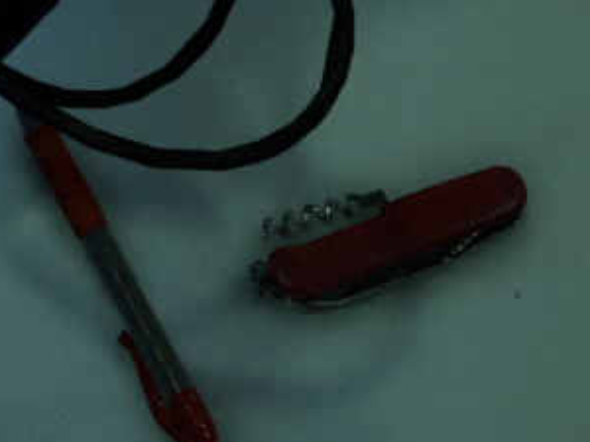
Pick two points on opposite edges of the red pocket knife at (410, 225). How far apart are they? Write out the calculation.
True span ≈ 9.5 cm
Opposite edges: (251, 279), (527, 187)
Span in the image = √((527 - 251)² + (279 - 187)²) = 291 px
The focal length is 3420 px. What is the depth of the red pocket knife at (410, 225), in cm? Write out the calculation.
Depth = focal length · true span / span in the image = 3420 · 9.5 / 291 = 111.6 cm
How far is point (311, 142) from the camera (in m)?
1.127
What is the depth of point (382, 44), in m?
1.139
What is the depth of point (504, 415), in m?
1.106
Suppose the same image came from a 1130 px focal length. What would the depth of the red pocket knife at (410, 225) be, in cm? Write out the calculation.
Depth = focal length · true span / span in the image = 1130 · 9.5 / 291 = 36.9 cm
